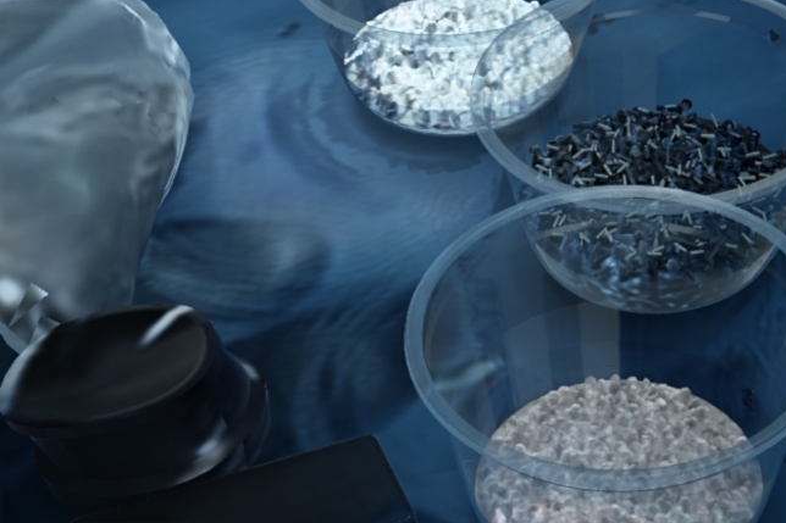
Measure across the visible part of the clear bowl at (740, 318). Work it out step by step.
True size ≈ 13.3 cm
Opposite edges: (420, 281), (779, 466)
Size in the image = √((779 − 420)² + (466 − 281)²) = 404 px
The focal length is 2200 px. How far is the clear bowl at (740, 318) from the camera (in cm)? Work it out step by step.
Distance from the camera = focal length × true size ÷ size in the image = 2200 × 13.3 ÷ 404 = 72.4 cm
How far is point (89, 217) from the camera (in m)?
0.820
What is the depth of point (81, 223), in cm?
81.8
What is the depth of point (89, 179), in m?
0.828
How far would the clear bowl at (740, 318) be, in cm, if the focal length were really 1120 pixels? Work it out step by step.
Distance from the camera = focal length × true size ÷ size in the image = 1120 × 13.3 ÷ 404 = 36.9 cm
